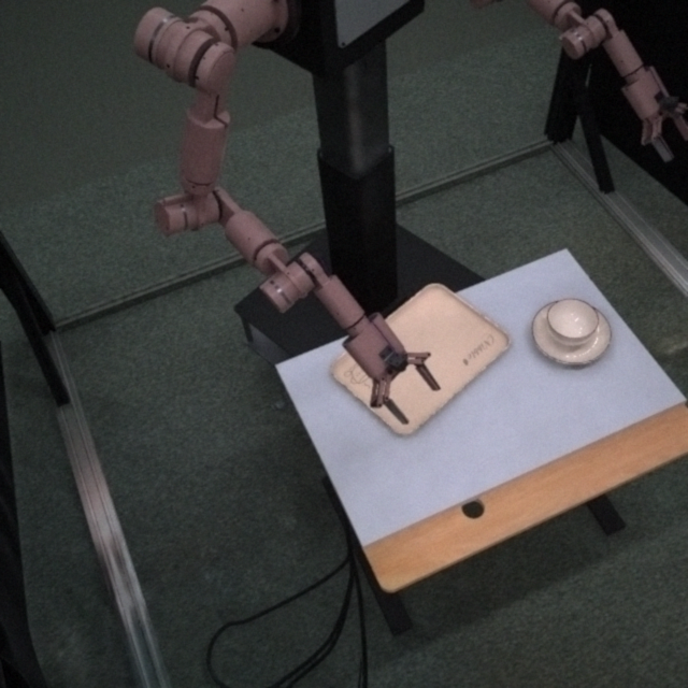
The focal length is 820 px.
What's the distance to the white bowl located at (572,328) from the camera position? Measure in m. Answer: 1.94 metres.
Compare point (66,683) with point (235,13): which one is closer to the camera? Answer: Point (235,13).
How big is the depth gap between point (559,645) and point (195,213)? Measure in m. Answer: 0.66 metres.
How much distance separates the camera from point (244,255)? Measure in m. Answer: 1.46 metres.
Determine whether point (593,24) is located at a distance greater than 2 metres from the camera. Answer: No.
